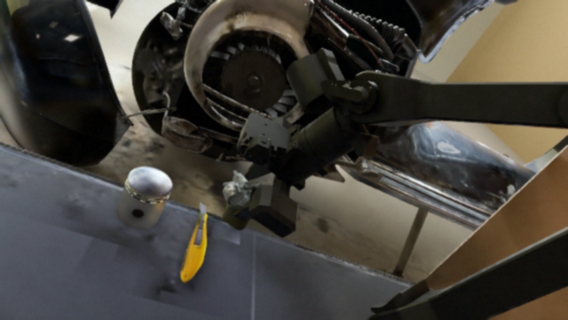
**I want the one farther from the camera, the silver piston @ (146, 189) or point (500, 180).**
point (500, 180)

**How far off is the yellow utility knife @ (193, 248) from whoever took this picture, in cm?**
about 49.5 cm

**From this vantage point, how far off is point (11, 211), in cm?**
about 43.2 cm

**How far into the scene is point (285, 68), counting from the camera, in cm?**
about 65.8 cm

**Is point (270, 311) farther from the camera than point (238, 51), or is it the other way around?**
point (238, 51)

